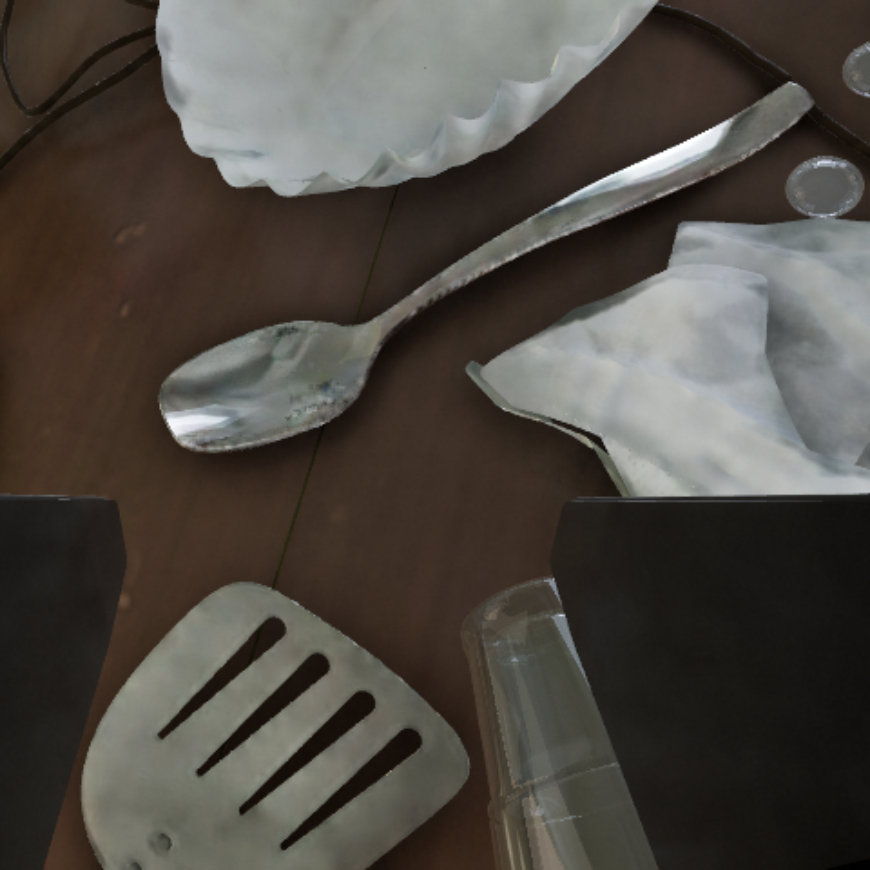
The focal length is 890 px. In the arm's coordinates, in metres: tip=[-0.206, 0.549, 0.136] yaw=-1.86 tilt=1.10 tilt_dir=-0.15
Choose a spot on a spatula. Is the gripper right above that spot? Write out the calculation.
Spatula: at (183, 807)
Going straight down, the gripper lands at: (442, 670)
Error right in the image ≈ -0.063 m
Error up in the image ≈ -0.031 m
Image right, in the arm's axes = (cos(yaw), sin(yaw)) = (cos(-1.86), sin(-1.86)) = (-0.285, -0.958)
Image up, in the arm's axes = (-sin(yaw), cos(yaw)) = (0.958, -0.285)
Move = error right × image right + error up × image up = -0.063 × (-0.285, -0.958) + (-0.031) × (0.958, -0.285) = (-0.012, 0.069) m
Goal = tip + move = (-0.206, 0.549) + (-0.012, 0.069) = (-0.218, 0.618) m
Length of the move = √((-0.012)² + 0.069²) = 0.070 m
Lined up (within 0.02 m)? 0.070 ≥ 0.02, so no
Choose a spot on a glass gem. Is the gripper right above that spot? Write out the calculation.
Glass gem: at (829, 182)
Going straight down, the gripper lands at: (442, 670)
Error right in the image ≈ 0.113 m
Error up in the image ≈ 0.124 m
Image right, in the arm's axes = (cos(yaw), sin(yaw)) = (cos(-1.86), sin(-1.86)) = (-0.285, -0.958)
Image up, in the arm's axes = (-sin(yaw), cos(yaw)) = (0.958, -0.285)
Move = error right × image right + error up × image up = 0.113 × (-0.285, -0.958) + 0.124 × (0.958, -0.285) = (0.087, -0.144) m
Goal = tip + move = (-0.206, 0.549) + (0.087, -0.144) = (-0.119, 0.405) m
Length of the move = √(0.087² + (-0.144)²) = 0.168 m
Lined up (within 0.02 m)? 0.168 ≥ 0.02, so no
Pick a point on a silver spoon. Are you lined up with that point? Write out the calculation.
Silver spoon: at (218, 388)
Going straight down, the gripper lands at: (442, 670)
Error right in the image ≈ -0.060 m
Error up in the image ≈ 0.083 m
Image right, in the arm's axes = (cos(yaw), sin(yaw)) = (cos(-1.86), sin(-1.86)) = (-0.285, -0.958)
Image up, in the arm's axes = (-sin(yaw), cos(yaw)) = (0.958, -0.285)
Move = error right × image right + error up × image up = -0.060 × (-0.285, -0.958) + 0.083 × (0.958, -0.285) = (0.097, 0.034) m
Goal = tip + move = (-0.206, 0.549) + (0.097, 0.034) = (-0.109, 0.583) m
Length of the move = √(0.097² + 0.034²) = 0.103 m
Lined up (within 0.02 m)? 0.103 ≥ 0.02, so no
